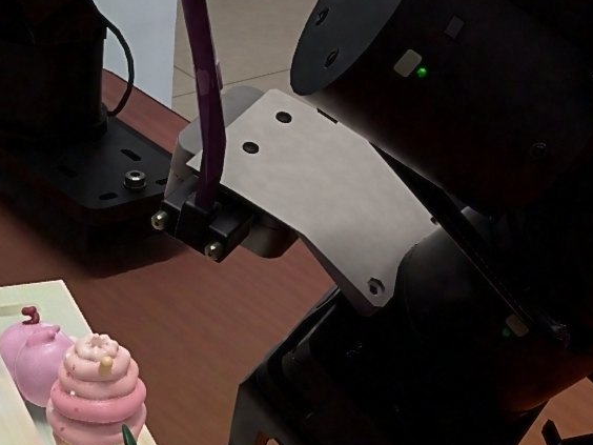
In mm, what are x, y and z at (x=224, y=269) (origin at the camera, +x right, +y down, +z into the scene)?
(-38, 25, 987)

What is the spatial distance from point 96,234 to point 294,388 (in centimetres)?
45.0

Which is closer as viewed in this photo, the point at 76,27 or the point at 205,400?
the point at 205,400

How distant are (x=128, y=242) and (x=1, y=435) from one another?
0.33 metres

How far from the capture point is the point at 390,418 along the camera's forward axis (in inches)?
19.90

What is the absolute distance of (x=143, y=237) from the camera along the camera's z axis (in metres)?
0.98

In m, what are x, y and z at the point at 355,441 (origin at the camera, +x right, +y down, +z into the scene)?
(0.016, 0.059, 0.506)

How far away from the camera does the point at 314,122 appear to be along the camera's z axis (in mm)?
557

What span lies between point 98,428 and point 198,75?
9.18 inches

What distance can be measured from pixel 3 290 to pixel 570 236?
430 mm

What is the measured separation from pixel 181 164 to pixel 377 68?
124mm

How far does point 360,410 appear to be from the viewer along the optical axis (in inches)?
19.71

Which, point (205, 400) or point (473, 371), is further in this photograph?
point (205, 400)

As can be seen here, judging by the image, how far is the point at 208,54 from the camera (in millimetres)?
487

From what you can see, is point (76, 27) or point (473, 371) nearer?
point (473, 371)

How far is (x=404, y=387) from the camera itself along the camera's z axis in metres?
0.51

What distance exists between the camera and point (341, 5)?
46.0 centimetres

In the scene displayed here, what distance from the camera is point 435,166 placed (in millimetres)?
452

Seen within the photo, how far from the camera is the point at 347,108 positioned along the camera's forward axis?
44.3cm

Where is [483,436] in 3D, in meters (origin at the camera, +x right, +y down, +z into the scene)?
(0.052, 0.060, 0.524)

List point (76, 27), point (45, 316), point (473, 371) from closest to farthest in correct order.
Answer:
point (473, 371)
point (45, 316)
point (76, 27)

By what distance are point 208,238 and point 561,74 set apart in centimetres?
12.8

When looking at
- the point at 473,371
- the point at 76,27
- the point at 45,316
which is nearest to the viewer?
the point at 473,371
